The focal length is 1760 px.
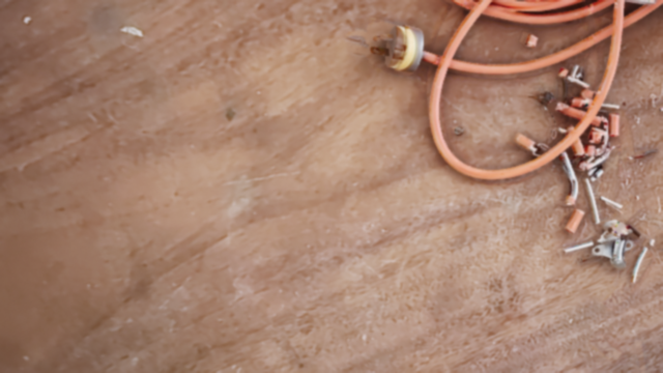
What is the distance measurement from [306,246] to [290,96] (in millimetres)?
123

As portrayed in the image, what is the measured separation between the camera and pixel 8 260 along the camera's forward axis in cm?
141.7

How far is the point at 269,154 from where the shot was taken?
4.662ft

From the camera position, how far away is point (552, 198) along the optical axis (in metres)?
1.399

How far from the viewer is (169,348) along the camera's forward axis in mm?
1394

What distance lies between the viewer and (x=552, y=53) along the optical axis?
1423 millimetres

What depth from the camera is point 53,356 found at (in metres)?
1.399

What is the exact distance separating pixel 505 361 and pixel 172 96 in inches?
13.49

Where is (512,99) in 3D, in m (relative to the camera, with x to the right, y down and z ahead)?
(0.145, -0.069, 1.417)

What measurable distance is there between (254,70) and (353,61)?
81 mm

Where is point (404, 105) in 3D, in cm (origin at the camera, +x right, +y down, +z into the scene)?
(5.9, -6.6, 142.2)

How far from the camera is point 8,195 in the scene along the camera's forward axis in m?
1.428

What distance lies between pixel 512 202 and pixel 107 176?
1.071 feet

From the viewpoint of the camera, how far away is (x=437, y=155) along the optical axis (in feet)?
4.632

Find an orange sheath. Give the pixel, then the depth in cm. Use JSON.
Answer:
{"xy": [575, 218], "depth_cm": 138.7}
